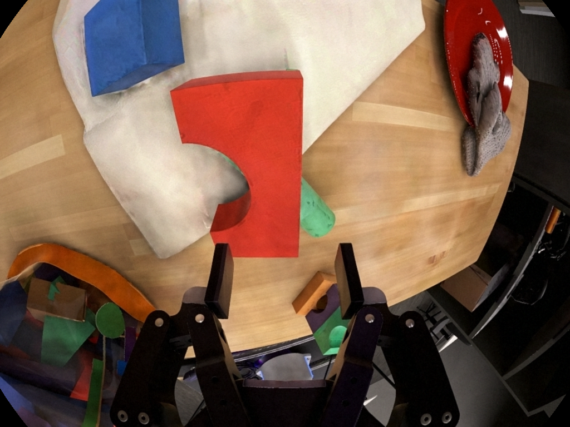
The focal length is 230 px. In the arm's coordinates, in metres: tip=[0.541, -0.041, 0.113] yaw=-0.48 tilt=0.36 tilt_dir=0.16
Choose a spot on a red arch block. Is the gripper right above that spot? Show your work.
Red arch block: at (211, 116)
Going straight down, the gripper lands at: (267, 211)
Offset right in the picture ≈ -0.032 m
Offset up in the picture ≈ 0.070 m
Picture right, in the arm's axes = (cos(yaw), sin(yaw)) = (cos(-0.48), sin(-0.48)) = (0.887, -0.462)
Picture up, in the arm's axes = (-sin(yaw), cos(yaw)) = (0.462, 0.887)
Move = offset right * picture right + offset up * picture up = -0.032 * (0.887, -0.462) + 0.070 * (0.462, 0.887) = (0.004, 0.077) m
Goal = tip + move = (0.541, -0.041) + (0.004, 0.077) = (0.545, 0.036) m
Length of the move = sqrt(0.004^2 + 0.077^2) = 0.077 m
Lined up (within 0.02 m)? 0.077 >= 0.02, so no
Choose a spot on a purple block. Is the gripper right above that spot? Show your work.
Purple block: at (317, 317)
Going straight down, the gripper lands at: (267, 211)
Offset right in the picture ≈ 0.072 m
Offset up in the picture ≈ -0.207 m
Picture right, in the arm's axes = (cos(yaw), sin(yaw)) = (cos(-0.48), sin(-0.48)) = (0.887, -0.462)
Picture up, in the arm's axes = (-sin(yaw), cos(yaw)) = (0.462, 0.887)
Move = offset right * picture right + offset up * picture up = 0.072 * (0.887, -0.462) + (-0.207) * (0.462, 0.887) = (-0.032, -0.217) m
Goal = tip + move = (0.541, -0.041) + (-0.032, -0.217) = (0.509, -0.258) m
Length of the move = sqrt((-0.032)^2 + (-0.217)^2) = 0.219 m
Lined up (within 0.02 m)? 0.219 >= 0.02, so no
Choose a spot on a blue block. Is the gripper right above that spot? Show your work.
Blue block: at (143, 27)
Going straight down, the gripper lands at: (267, 211)
Offset right in the picture ≈ -0.071 m
Offset up in the picture ≈ 0.132 m
Picture right, in the arm's axes = (cos(yaw), sin(yaw)) = (cos(-0.48), sin(-0.48)) = (0.887, -0.462)
Picture up, in the arm's axes = (-sin(yaw), cos(yaw)) = (0.462, 0.887)
Move = offset right * picture right + offset up * picture up = -0.071 * (0.887, -0.462) + 0.132 * (0.462, 0.887) = (-0.002, 0.150) m
Goal = tip + move = (0.541, -0.041) + (-0.002, 0.150) = (0.539, 0.109) m
Length of the move = sqrt((-0.002)^2 + 0.150^2) = 0.150 m
Lined up (within 0.02 m)? 0.150 >= 0.02, so no
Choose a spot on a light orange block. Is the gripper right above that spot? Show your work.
Light orange block: at (316, 283)
Going straight down, the gripper lands at: (267, 211)
Offset right in the picture ≈ 0.079 m
Offset up in the picture ≈ -0.163 m
Picture right, in the arm's axes = (cos(yaw), sin(yaw)) = (cos(-0.48), sin(-0.48)) = (0.887, -0.462)
Picture up, in the arm's axes = (-sin(yaw), cos(yaw)) = (0.462, 0.887)
Move = offset right * picture right + offset up * picture up = 0.079 * (0.887, -0.462) + (-0.163) * (0.462, 0.887) = (-0.005, -0.181) m
Goal = tip + move = (0.541, -0.041) + (-0.005, -0.181) = (0.536, -0.222) m
Length of the move = sqrt((-0.005)^2 + (-0.181)^2) = 0.181 m
Lined up (within 0.02 m)? 0.181 >= 0.02, so no
